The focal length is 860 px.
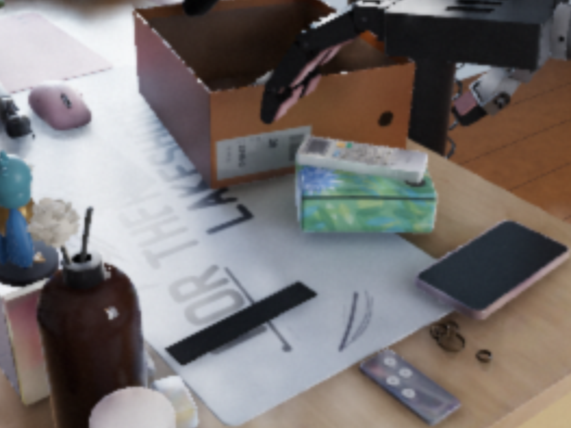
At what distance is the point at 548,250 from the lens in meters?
0.868

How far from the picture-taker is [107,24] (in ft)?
4.706

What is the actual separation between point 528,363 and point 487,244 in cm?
16.4

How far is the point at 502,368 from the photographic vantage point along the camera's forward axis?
73.7cm

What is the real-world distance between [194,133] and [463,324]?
38.7 cm

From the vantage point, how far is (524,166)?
259.8 centimetres

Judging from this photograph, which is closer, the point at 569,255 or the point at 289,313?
the point at 289,313

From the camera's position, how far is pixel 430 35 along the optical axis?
2.313 ft

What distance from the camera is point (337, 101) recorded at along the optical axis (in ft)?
3.220

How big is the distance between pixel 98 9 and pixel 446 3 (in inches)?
35.94

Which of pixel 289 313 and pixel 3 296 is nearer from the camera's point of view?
pixel 3 296

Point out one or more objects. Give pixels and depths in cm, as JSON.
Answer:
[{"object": "black smartphone", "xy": [498, 259], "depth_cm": 85.1}]

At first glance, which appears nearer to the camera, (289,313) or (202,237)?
(289,313)

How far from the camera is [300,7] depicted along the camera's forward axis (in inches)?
48.62

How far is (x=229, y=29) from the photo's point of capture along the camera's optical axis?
3.955ft

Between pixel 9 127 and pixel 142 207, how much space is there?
0.780 feet

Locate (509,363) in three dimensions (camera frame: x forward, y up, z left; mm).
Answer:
(742, -128, -192)

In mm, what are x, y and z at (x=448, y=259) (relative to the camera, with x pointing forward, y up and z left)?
(847, -45, -160)
